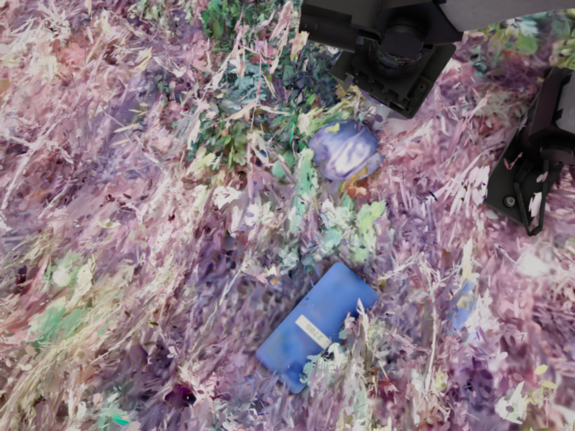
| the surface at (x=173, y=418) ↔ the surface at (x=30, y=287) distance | 0.262 metres |
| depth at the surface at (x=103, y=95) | 0.754 metres |
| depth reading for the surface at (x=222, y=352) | 0.678 metres |
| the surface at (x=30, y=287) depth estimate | 0.702 metres |
